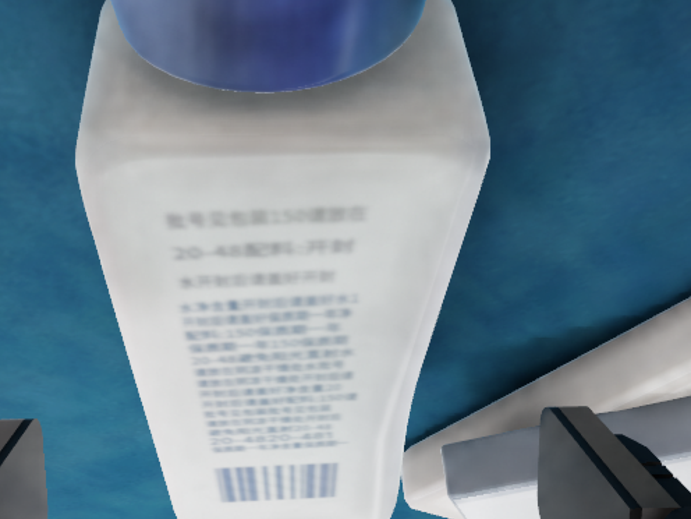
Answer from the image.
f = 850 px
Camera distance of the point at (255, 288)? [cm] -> Around 14.1 cm.
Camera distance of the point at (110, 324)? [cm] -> Around 22.4 cm.
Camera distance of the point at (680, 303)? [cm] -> Around 23.0 cm.
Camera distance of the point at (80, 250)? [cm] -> Around 19.9 cm.
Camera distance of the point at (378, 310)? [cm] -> Around 14.9 cm.
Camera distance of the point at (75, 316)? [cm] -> Around 22.0 cm.
